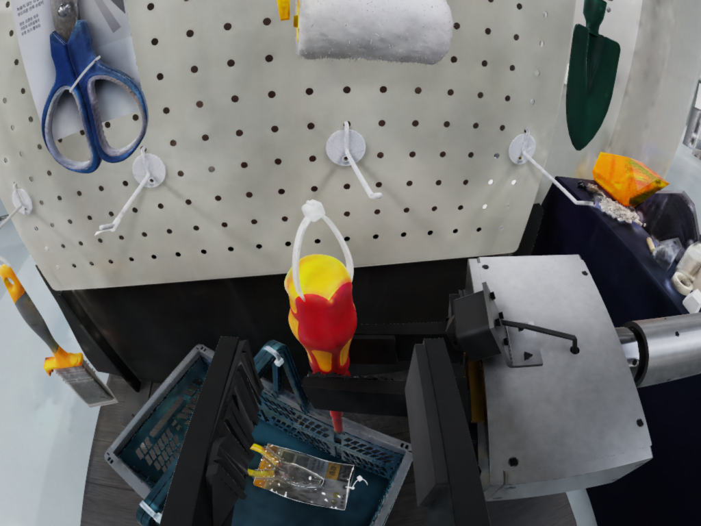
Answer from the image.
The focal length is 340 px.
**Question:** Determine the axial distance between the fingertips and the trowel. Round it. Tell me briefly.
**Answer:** Estimated 16 cm.

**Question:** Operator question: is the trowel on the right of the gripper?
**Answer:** Yes.

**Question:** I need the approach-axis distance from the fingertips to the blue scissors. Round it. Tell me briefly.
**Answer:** Approximately 10 cm.

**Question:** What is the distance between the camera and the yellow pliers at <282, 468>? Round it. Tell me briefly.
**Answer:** Somewhere near 40 cm.

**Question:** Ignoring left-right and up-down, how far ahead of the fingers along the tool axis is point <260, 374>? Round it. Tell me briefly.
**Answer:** About 9 cm along the axis.

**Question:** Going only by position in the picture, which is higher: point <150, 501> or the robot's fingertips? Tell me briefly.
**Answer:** In the picture, the robot's fingertips appear higher than point <150, 501>.

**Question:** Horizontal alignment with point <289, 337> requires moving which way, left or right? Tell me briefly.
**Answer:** Easy: left.

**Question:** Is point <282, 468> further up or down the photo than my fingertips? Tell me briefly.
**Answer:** In the photo, point <282, 468> appears further down.

